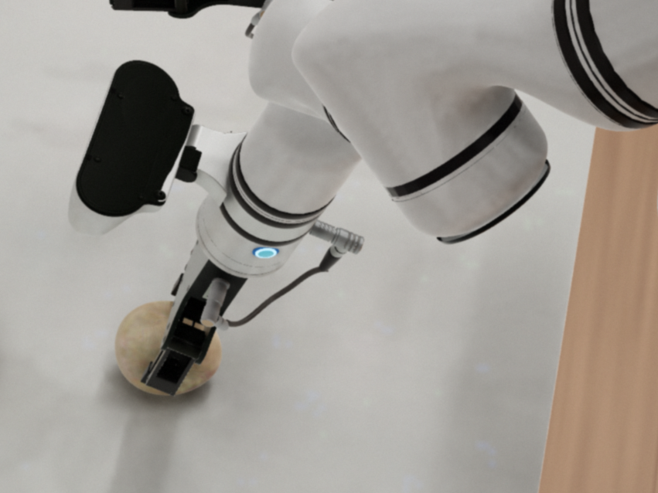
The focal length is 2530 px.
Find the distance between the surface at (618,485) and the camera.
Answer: 256 cm.
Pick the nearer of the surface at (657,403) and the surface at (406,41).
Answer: The surface at (406,41).
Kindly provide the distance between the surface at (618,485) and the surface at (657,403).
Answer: 13 cm.
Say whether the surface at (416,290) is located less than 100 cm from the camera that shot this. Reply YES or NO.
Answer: NO.
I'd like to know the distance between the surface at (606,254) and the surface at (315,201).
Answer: 155 cm.
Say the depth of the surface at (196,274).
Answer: 144 cm.
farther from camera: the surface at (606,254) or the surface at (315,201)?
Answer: The surface at (606,254).
